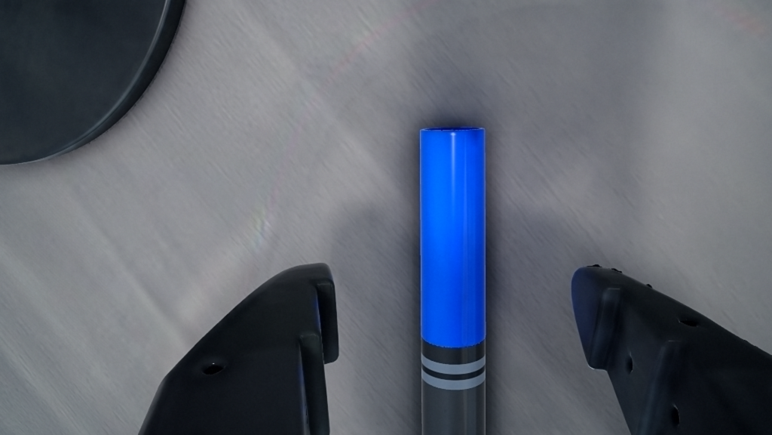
### From the fingertips, how would one move along the gripper's axes to arrive at the blue capped marker @ (465, 395)? Reply in plain English.
You'd move 1 cm right, 5 cm down and 3 cm forward.

### How deep is the point at (185, 134) relative to the fingertips, in the gripper's pointing direction? Reply in plain English.
8 cm.

### What translation of the gripper, in its own frame, lands the fingertips on the point at (454, 42)? Reply in plain English.
That's 1 cm right, 1 cm up and 7 cm forward.

### Teleop check — nudging the hand 13 cm forward, would it still be short of the point at (52, 131)?
nope

